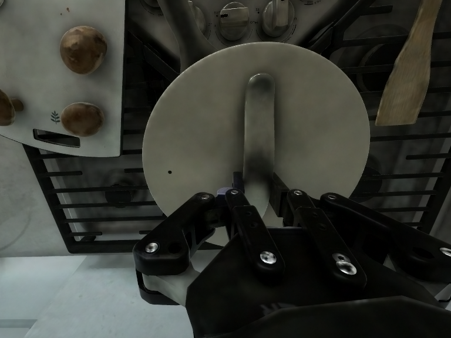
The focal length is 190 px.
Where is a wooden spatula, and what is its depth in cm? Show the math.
Position in the image: (410, 83)
Edge pixels: (396, 58), (430, 70)
Size in pixels = sqrt((430 - 396)^2 + (70 - 58)^2) = 36 px
True size ≈ 5.2 cm
Depth = focal length * true size / size in pixels = 190 * 5.2 / 36 = 27.4 cm
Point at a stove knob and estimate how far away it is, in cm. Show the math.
Position in the image: (228, 25)
Edge pixels: (218, 21), (248, 21)
Size in pixels = 248 - 218 = 30 px
True size ≈ 4.3 cm
Depth = focal length * true size / size in pixels = 190 * 4.3 / 30 = 27.2 cm
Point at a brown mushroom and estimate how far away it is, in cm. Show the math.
Position in the image: (74, 116)
Edge pixels: (77, 136), (86, 102)
Size in pixels = sqrt((86 - 77)^2 + (136 - 102)^2) = 35 px
True size ≈ 5.0 cm
Depth = focal length * true size / size in pixels = 190 * 5.0 / 35 = 27.1 cm
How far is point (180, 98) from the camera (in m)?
0.15
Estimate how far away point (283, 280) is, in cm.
6.8
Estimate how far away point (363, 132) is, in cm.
15.8
